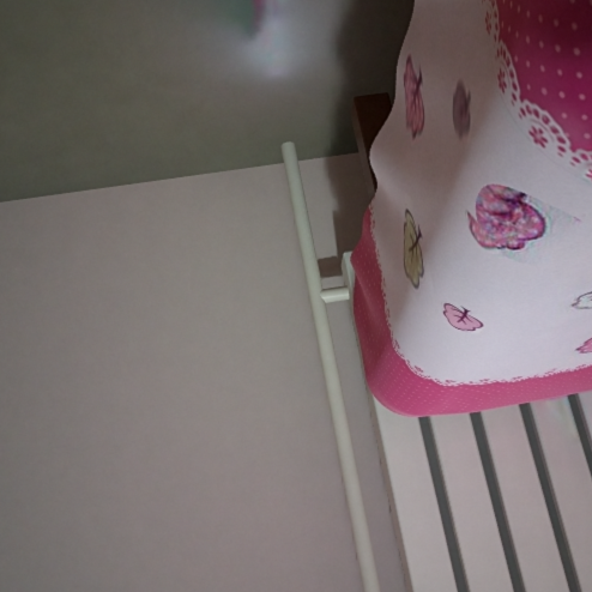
**0.5 m: is point [490, 388] farther than that from the camera? Reply YES or NO.**
YES

**Is the camera more than 3 m away from point [308, 49]? Reply YES or NO.**
NO

**Pick the farther one: point [581, 228] or point [352, 54].**
point [352, 54]

**How far away from the viewer does point [393, 158] sit?**
approx. 0.703 m

**Tell me the distance from the viewpoint to point [296, 198].**
approx. 1.262 m

**What's the straight distance from point [490, 388] over to point [352, 54]?**
approx. 0.548 m

**Say how far point [387, 405] is from point [308, 49].**
approx. 0.541 m

